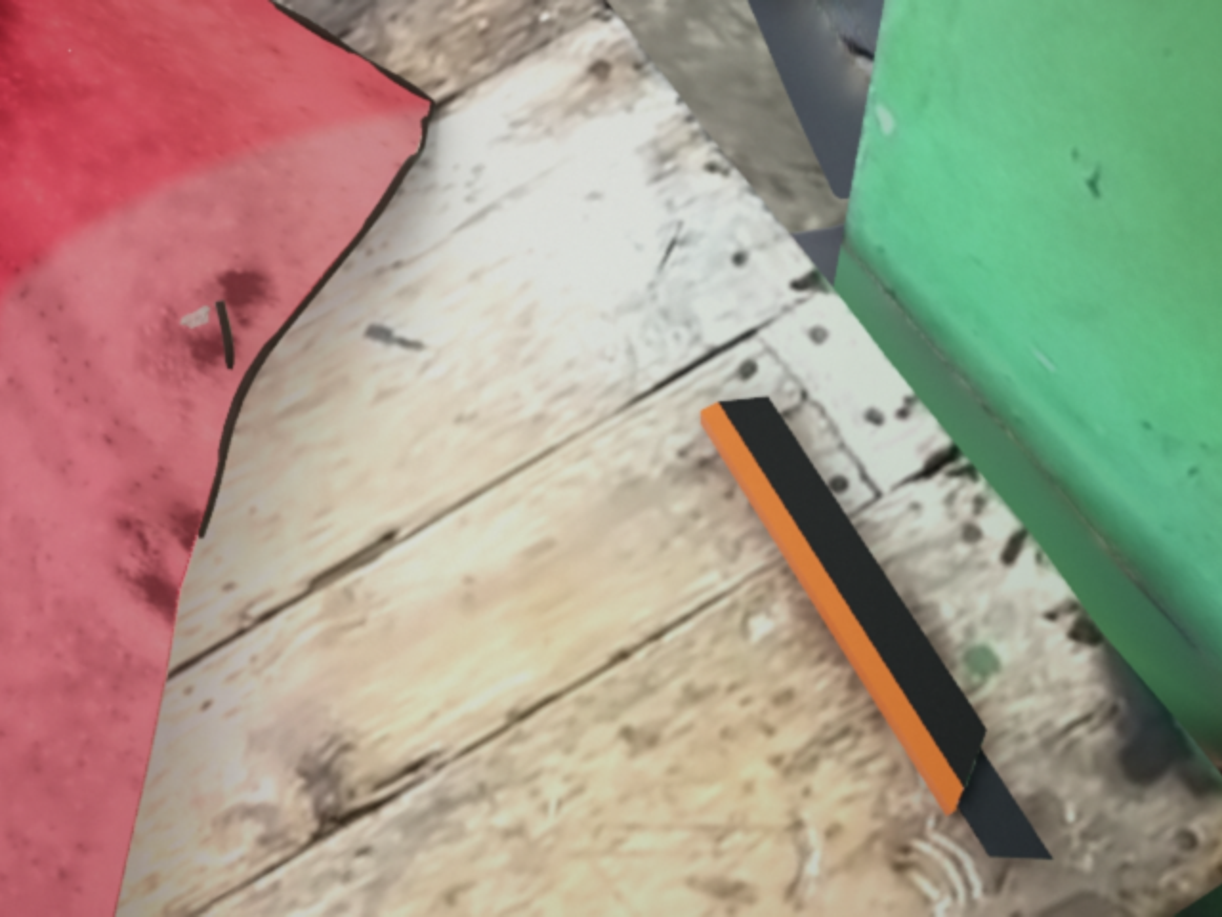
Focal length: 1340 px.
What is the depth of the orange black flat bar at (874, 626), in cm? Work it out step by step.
Physical size: about 15.0 cm
Opposite edges: (732, 399), (1019, 857)
Size in pixels = sqrt((1019 - 732)^2 + (857 - 399)^2) = 540 px
Distance from the camera = focal length * physical size / size in pixels = 1340 * 15.0 / 540 = 37.2 cm
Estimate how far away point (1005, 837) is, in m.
0.36
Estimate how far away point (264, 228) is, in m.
0.41
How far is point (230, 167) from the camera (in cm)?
41.4
